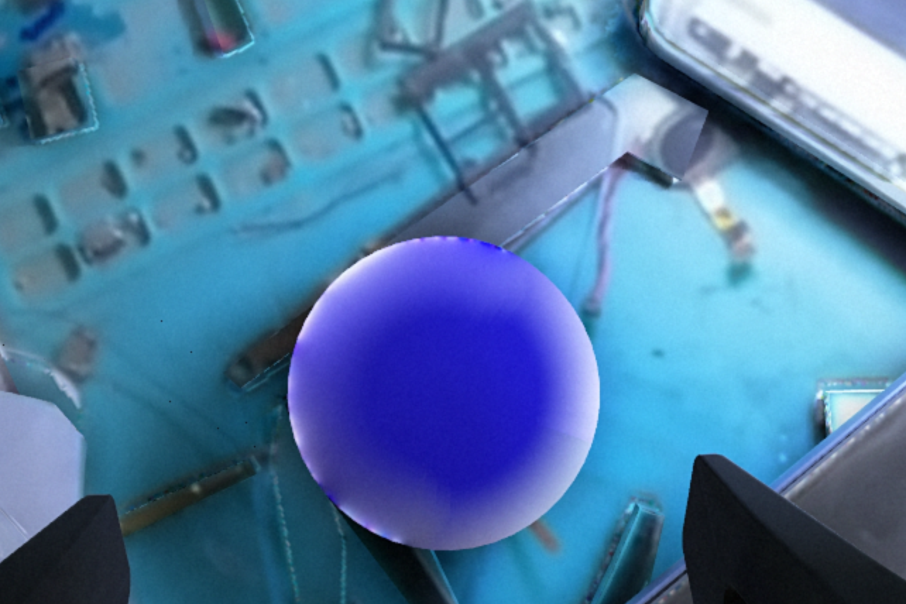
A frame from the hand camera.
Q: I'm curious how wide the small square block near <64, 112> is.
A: 0.4 in.
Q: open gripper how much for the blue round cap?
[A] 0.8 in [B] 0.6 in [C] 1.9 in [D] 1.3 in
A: [C] 1.9 in
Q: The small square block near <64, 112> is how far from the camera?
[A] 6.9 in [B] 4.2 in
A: [A] 6.9 in
